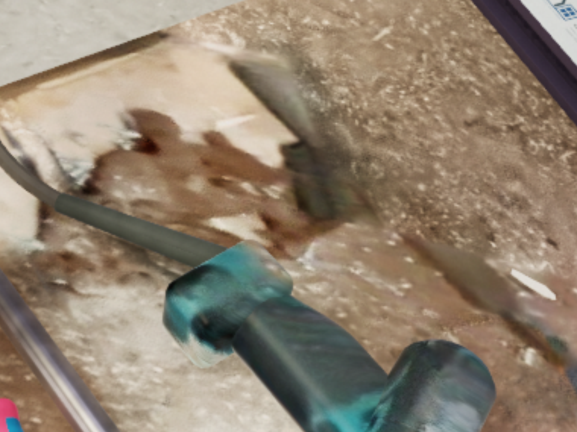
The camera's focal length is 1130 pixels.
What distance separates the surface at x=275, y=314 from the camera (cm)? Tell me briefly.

It's 63.1 centimeters away.

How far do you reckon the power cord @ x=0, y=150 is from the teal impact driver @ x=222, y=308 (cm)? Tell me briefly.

My estimate is 18.2 centimeters.

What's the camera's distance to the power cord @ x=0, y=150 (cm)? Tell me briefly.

69.7 centimeters, roughly.

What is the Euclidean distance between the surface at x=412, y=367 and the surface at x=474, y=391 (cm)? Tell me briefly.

Roughly 3.6 centimeters in a straight line.

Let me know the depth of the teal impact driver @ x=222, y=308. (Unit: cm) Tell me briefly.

Roughly 62.4 centimeters.

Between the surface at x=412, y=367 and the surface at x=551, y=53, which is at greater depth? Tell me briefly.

The surface at x=551, y=53 is further away.

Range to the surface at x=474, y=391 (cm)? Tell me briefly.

Close to 60.5 centimeters.

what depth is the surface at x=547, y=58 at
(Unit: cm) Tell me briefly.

The camera is 85.9 centimeters from the surface at x=547, y=58.

